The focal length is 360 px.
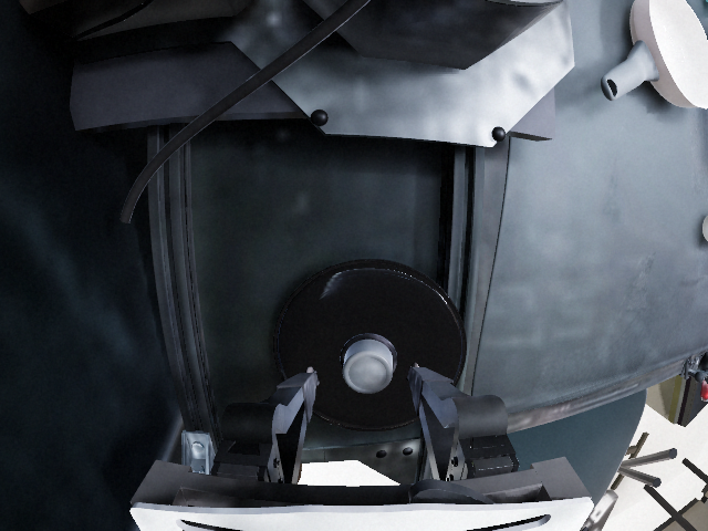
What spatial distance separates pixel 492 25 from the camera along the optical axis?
103 millimetres

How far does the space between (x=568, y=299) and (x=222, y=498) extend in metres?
0.26

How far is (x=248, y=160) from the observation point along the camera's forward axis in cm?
19.0

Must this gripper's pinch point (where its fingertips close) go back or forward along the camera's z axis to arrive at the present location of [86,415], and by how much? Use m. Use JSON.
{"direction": "back", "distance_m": 0.088}

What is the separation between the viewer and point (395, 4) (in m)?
0.10

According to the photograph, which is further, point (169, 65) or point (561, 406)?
point (561, 406)

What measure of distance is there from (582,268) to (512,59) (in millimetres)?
166

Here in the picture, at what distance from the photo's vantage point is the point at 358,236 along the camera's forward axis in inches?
8.24

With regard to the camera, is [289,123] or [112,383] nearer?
[112,383]

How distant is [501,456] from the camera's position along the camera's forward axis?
4.13 inches

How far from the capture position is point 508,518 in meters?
0.08

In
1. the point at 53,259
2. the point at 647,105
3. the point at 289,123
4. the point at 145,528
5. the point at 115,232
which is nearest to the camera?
the point at 145,528

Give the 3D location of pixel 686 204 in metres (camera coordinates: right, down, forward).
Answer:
(0.333, -0.061, 0.245)

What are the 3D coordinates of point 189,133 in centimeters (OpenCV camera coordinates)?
(-6.3, -5.1, 12.1)

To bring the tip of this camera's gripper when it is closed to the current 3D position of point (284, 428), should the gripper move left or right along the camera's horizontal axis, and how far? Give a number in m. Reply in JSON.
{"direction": "left", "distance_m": 0.033}

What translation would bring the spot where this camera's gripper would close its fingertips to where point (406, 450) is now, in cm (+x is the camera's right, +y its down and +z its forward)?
(3.5, 8.0, 5.2)

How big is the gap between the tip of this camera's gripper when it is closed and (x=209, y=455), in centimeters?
11.6

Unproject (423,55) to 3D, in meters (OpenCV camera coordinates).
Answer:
(0.032, -0.096, 0.143)

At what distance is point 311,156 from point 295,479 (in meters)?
0.17

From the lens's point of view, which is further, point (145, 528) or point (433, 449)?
point (433, 449)

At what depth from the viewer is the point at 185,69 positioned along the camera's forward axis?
14.2cm

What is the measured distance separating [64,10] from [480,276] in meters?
0.28

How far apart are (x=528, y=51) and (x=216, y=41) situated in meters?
0.16

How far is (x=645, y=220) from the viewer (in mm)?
239

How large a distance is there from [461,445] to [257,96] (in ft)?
0.56

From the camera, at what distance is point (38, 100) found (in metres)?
0.11

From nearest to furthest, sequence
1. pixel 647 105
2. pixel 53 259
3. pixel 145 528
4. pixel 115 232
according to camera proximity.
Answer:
pixel 145 528
pixel 53 259
pixel 115 232
pixel 647 105
